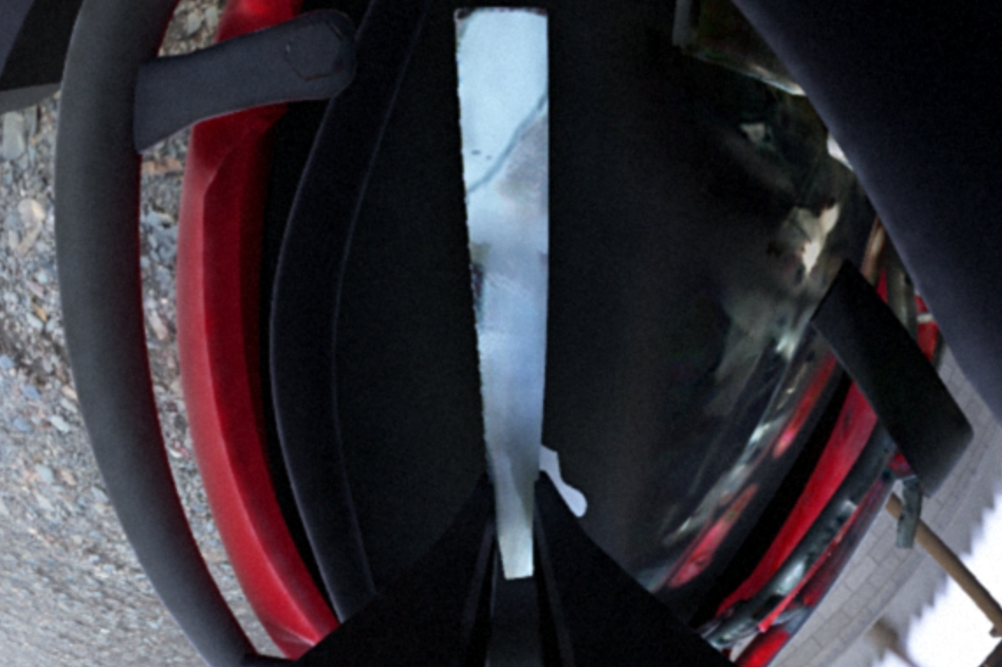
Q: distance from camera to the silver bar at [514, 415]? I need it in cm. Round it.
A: Seen from the camera, the silver bar at [514, 415] lies at a depth of 8 cm.
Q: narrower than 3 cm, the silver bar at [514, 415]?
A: yes
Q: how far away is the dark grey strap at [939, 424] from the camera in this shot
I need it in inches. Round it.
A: In camera coordinates, the dark grey strap at [939, 424] has a depth of 3 in.
